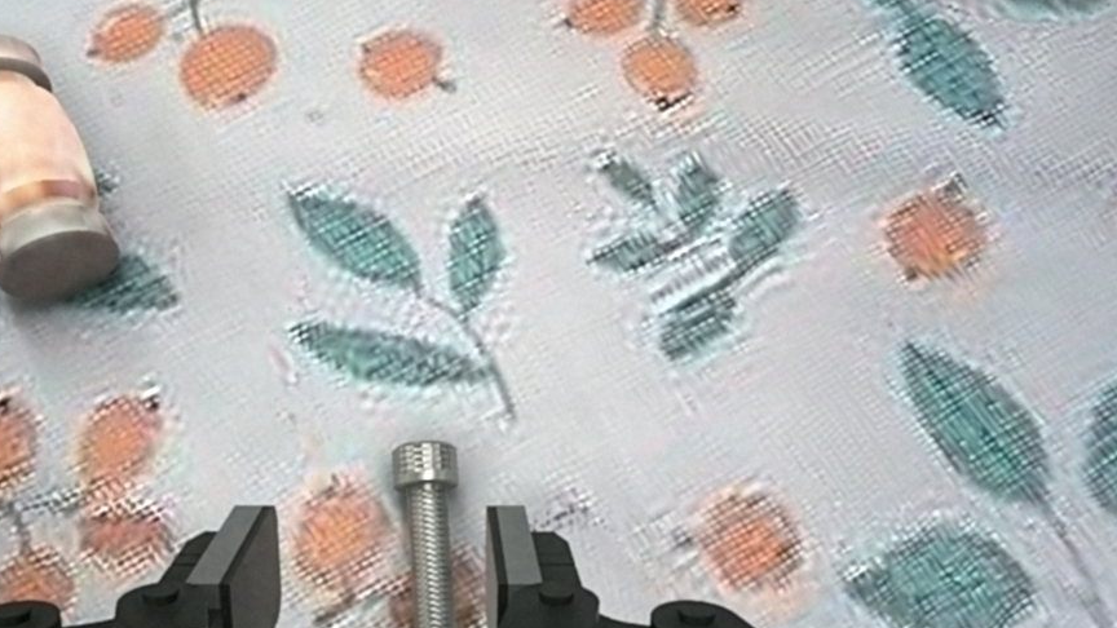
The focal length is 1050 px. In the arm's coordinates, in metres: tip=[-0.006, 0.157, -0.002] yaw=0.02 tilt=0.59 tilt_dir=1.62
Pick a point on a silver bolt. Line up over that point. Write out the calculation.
Silver bolt: pixel (428, 481)
Going straight down, the gripper lands at: (406, 619)
Error right in the picture ≈ 0.006 m
Error up in the picture ≈ 0.031 m
Picture right, in the arm's axes = (cos(yaw), sin(yaw)) = (cos(0.02), sin(0.02)) = (1.000, 0.020)
Picture up, in the arm's axes = (-sin(yaw), cos(yaw)) = (-0.020, 1.000)
Move = error right × picture right + error up × picture up = 0.006 × (1.000, 0.020) + 0.031 × (-0.020, 1.000) = (0.005, 0.031) m
New position = tip + move = (-0.006, 0.157) + (0.005, 0.031) = (-0.001, 0.188) m
Length of the move = √(0.005² + 0.031²) = 0.031 m
Lined up already (within 0.02 m)? 0.031 ≥ 0.02, so no
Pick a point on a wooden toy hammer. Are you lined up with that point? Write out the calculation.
Wooden toy hammer: pixel (22, 189)
Going straight down, the gripper lands at: (406, 619)
Error right in the picture ≈ -0.091 m
Error up in the picture ≈ 0.100 m
Picture right, in the arm's axes = (cos(yaw), sin(yaw)) = (cos(0.02), sin(0.02)) = (1.000, 0.020)
Picture up, in the arm's axes = (-sin(yaw), cos(yaw)) = (-0.020, 1.000)
Move = error right × picture right + error up × picture up = -0.091 × (1.000, 0.020) + 0.100 × (-0.020, 1.000) = (-0.093, 0.098) m
New position = tip + move = (-0.006, 0.157) + (-0.093, 0.098) = (-0.099, 0.255) m
Length of the move = √((-0.093)² + 0.098²) = 0.135 m
Lined up (within 0.02 m)? 0.135 ≥ 0.02, so no
